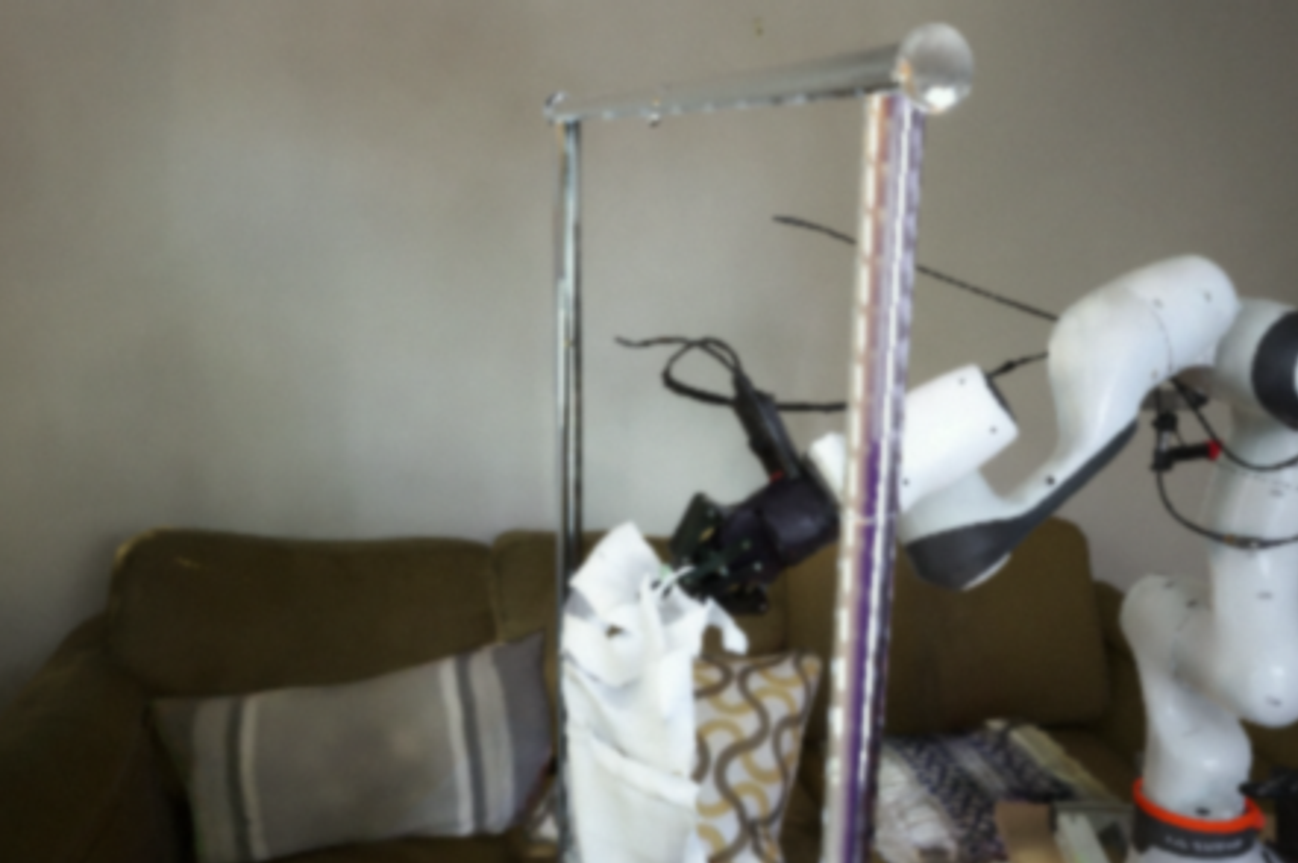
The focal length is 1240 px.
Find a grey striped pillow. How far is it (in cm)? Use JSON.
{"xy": [497, 723], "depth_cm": 214.9}
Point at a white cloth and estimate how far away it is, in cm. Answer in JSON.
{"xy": [638, 794], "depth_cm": 102.4}
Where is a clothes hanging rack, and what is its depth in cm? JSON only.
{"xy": [891, 180], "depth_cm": 51.5}
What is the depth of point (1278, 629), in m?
1.264
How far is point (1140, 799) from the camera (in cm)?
140.6
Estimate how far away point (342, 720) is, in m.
2.113
